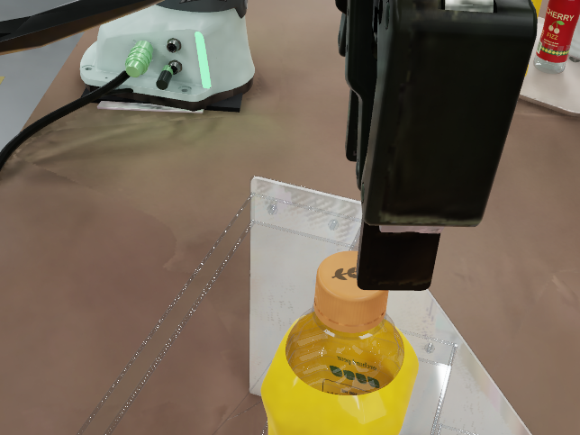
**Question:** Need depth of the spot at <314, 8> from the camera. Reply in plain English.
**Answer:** Looks like 130 centimetres.

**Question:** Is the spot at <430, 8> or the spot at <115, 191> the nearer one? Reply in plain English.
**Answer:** I'd say the spot at <430, 8>.

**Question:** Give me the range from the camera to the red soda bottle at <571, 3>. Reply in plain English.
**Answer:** 107 centimetres from the camera.

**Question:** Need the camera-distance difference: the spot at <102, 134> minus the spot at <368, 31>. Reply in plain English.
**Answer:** That's about 77 centimetres.

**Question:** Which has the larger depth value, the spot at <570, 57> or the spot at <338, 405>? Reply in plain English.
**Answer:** The spot at <570, 57> is further.

